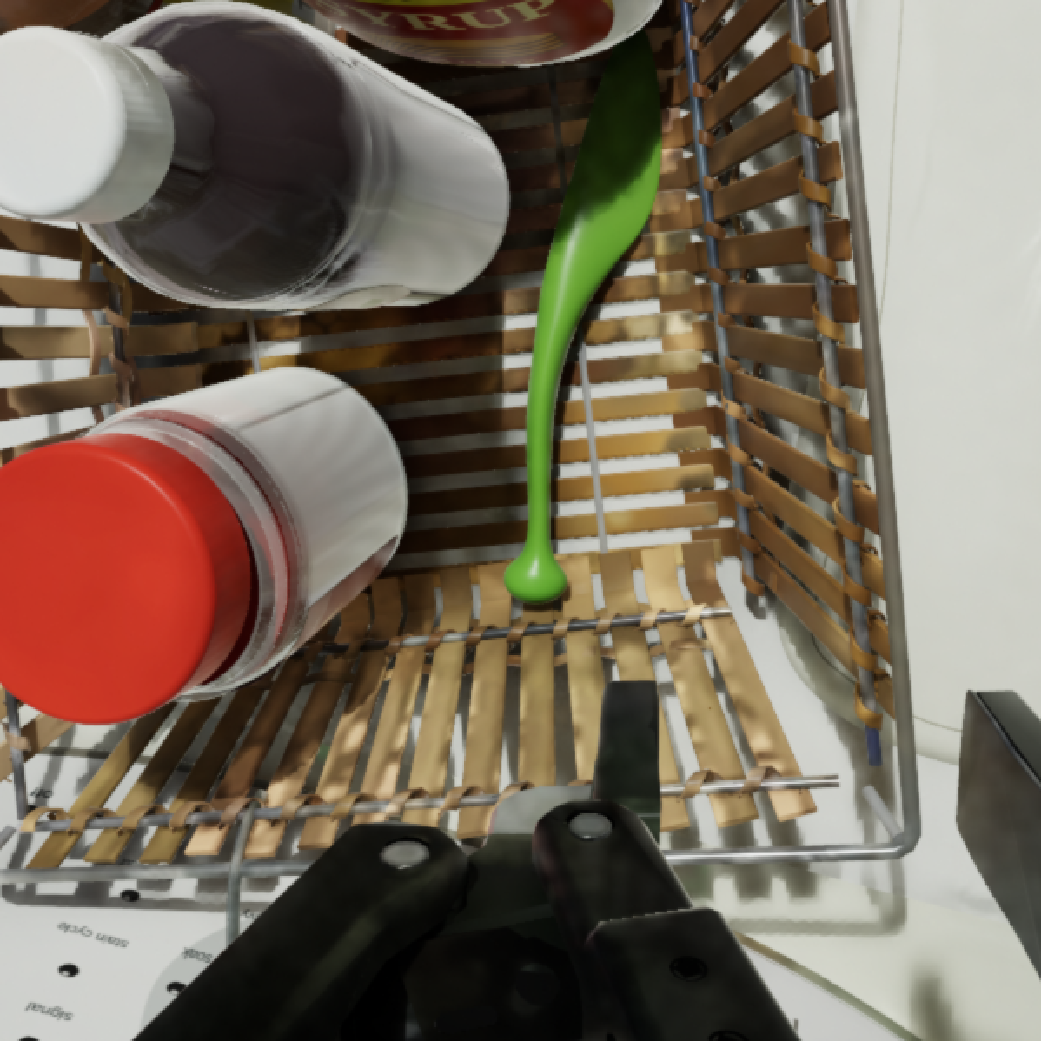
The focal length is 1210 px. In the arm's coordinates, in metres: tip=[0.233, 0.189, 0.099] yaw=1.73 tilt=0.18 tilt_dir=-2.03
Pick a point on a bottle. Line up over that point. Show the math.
Bottle: pixel (157, 159)
Spot straight below the gripper: (805, 533)
Gap right in the image ≈ -0.109 m
Gap up in the image ≈ 0.082 m
Image right, in the arm's axes = (cos(yaw), sin(yaw)) = (cos(1.73), sin(1.73)) = (-0.159, 0.987)
Image up, in the arm's axes = (-sin(yaw), cos(yaw)) = (-0.987, -0.159)
Move = gap right · image right + gap up · image up = -0.109 · (-0.159, 0.987) + 0.082 · (-0.987, -0.159) = (-0.064, -0.121) m
Goal = tip + move = (0.233, 0.189) + (-0.064, -0.121) = (0.169, 0.068) m
Distance to move = √((-0.064)² + (-0.121)²) = 0.137 m
Lined up already (within 0.02 m)? 0.137 ≥ 0.02, so no
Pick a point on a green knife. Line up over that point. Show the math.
Green knife: pixel (603, 212)
Spot straight below the gripper: (805, 533)
Gap right in the image ≈ -0.061 m
Gap up in the image ≈ 0.085 m
Image right, in the arm's axes = (cos(yaw), sin(yaw)) = (cos(1.73), sin(1.73)) = (-0.159, 0.987)
Image up, in the arm's axes = (-sin(yaw), cos(yaw)) = (-0.987, -0.159)
Move = gap right · image right + gap up · image up = -0.061 · (-0.159, 0.987) + 0.085 · (-0.987, -0.159) = (-0.074, -0.074) m
Goal = tip + move = (0.233, 0.189) + (-0.074, -0.074) = (0.159, 0.115) m
Distance to move = √((-0.074)² + (-0.074)²) = 0.105 m
Lined up already (within 0.02 m)? 0.105 ≥ 0.02, so no
